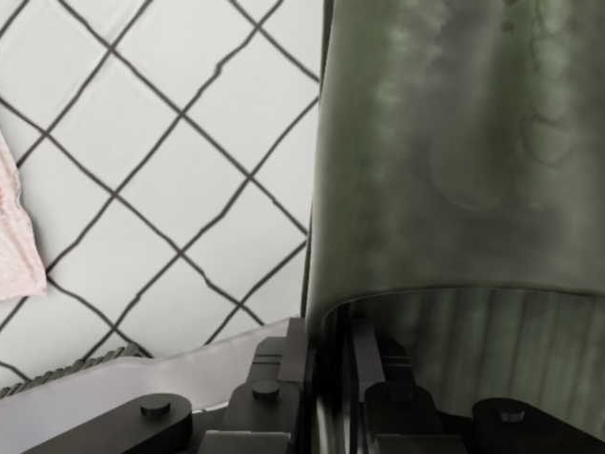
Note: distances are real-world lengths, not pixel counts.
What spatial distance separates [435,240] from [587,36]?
4.0 cm

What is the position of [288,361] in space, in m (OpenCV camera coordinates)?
(-0.003, 0.027, 0.130)

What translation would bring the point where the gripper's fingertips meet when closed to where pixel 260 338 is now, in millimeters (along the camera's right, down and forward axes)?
(-23, 10, 97)

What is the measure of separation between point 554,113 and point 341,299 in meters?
0.047

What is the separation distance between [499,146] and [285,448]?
59 mm

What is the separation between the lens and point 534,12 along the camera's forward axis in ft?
0.337

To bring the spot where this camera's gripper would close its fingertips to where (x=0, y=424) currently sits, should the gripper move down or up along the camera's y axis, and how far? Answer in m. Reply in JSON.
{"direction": "down", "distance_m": 0.048}

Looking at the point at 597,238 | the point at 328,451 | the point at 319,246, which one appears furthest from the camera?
the point at 328,451

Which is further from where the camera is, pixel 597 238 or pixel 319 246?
pixel 319 246

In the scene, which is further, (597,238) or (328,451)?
(328,451)

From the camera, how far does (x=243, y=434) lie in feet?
0.303

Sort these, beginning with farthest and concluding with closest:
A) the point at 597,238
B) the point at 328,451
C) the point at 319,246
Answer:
1. the point at 328,451
2. the point at 319,246
3. the point at 597,238

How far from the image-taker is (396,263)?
0.108 metres

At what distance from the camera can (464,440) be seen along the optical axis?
0.109 m

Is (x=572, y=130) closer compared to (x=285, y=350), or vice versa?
(x=572, y=130)

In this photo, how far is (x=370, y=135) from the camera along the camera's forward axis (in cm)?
11.4

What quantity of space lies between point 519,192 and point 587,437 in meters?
0.040

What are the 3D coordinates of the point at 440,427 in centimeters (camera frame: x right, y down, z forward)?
(2.2, 3.2, 10.3)

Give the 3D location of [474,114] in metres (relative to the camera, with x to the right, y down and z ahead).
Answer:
(0.029, -0.019, 0.109)

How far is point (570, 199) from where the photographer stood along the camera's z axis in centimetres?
9.9

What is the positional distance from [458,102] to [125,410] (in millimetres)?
77

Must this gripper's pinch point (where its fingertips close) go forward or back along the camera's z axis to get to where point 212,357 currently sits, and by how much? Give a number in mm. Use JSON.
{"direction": "forward", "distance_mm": 101}

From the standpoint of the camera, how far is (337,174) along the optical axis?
0.118m

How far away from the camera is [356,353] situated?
13.4 centimetres

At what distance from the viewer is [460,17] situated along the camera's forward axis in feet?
0.360

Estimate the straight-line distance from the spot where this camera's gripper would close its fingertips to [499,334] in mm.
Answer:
44
